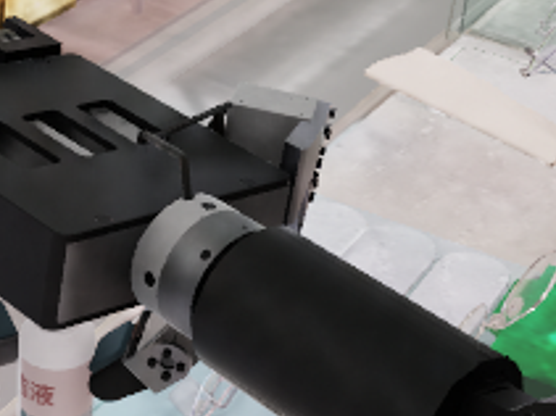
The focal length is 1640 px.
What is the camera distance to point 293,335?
0.468 meters

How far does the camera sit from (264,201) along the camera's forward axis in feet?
1.810

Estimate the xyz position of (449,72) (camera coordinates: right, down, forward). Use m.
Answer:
(0.112, -0.089, 1.071)

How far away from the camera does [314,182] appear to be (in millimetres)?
605

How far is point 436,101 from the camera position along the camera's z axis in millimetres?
1046

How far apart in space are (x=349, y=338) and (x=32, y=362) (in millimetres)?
229

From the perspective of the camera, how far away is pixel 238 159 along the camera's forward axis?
1.848 ft

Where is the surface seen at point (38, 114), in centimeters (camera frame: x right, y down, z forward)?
(-8.4, -3.3, 57.1)

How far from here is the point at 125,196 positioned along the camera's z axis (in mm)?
522

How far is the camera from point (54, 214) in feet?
1.645

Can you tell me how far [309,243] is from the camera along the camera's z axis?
0.497 metres
